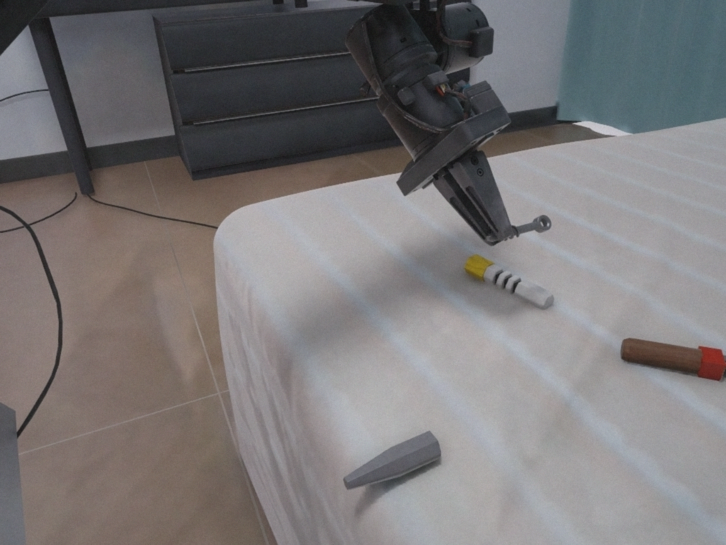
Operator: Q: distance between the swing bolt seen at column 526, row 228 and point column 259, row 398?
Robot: 34.4 cm
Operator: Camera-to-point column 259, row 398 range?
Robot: 61.7 cm
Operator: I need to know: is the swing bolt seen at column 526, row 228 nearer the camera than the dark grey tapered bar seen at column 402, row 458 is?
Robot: no
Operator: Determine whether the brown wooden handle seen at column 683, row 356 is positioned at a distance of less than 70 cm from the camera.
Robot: yes
